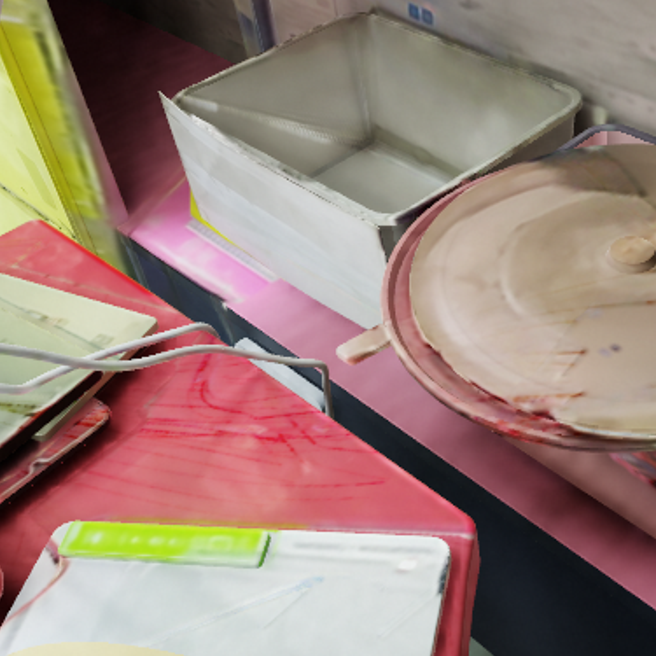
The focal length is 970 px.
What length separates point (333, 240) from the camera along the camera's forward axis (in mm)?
588

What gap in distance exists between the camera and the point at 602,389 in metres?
0.416

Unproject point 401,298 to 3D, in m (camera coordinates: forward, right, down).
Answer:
(0.494, 0.038, -0.015)

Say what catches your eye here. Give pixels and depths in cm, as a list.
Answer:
- round lid (632, 233): 48.6 cm
- grey tub (343, 114): 77.9 cm

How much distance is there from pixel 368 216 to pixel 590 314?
0.489 feet

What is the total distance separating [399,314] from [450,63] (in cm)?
27.8

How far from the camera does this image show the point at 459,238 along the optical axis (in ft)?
1.683

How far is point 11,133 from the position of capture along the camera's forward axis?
0.741 meters

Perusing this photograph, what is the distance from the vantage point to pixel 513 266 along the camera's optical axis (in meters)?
0.484

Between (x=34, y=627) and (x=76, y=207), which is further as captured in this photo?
(x=76, y=207)

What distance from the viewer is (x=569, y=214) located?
0.508 meters

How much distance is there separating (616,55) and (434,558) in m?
0.382

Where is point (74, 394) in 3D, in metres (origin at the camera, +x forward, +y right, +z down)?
(0.390, -0.096, 0.025)

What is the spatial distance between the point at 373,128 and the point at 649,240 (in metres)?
0.363

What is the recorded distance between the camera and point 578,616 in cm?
52.7

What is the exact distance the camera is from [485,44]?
666 mm
